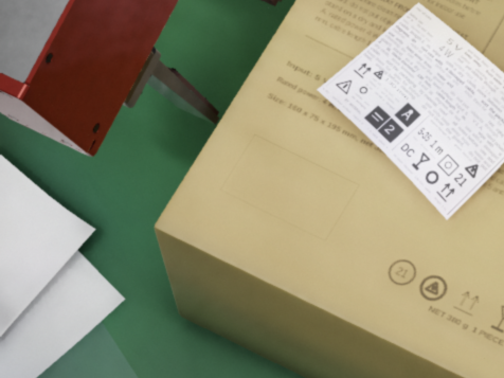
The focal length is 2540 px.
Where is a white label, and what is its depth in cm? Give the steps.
Pixel: (393, 86)
Edges: (384, 152), (482, 54)
Apparent size = √((482 − 384)² + (152 − 54)²) = 139 px
Actual size ≈ 6.1 cm
Depth = focal length × actual size / apparent size = 2540 × 6.1 / 139 = 111.5 cm
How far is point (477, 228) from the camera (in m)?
1.054
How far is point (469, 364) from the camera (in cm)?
103.0
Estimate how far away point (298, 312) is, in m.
1.057
